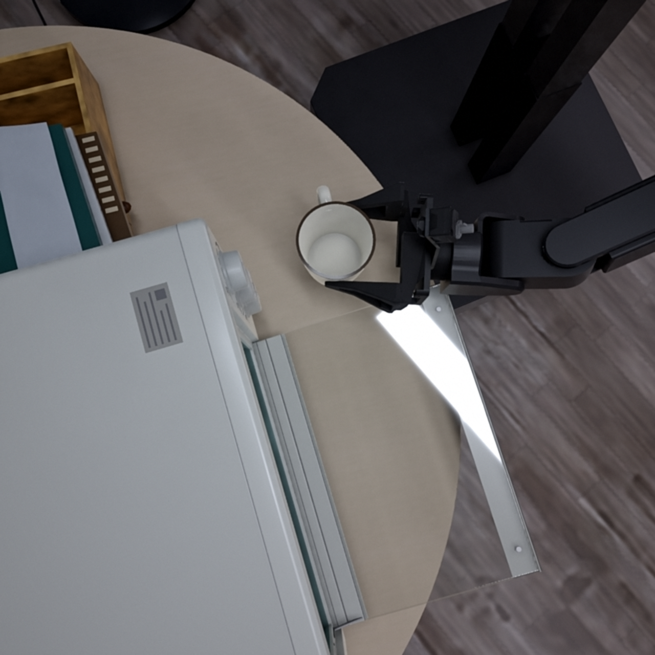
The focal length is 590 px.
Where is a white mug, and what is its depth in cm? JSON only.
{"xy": [335, 225], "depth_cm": 63.6}
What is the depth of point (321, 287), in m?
0.73
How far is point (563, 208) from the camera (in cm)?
127.8
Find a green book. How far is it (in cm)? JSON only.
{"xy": [83, 224], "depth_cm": 61.0}
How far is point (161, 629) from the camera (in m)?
0.41
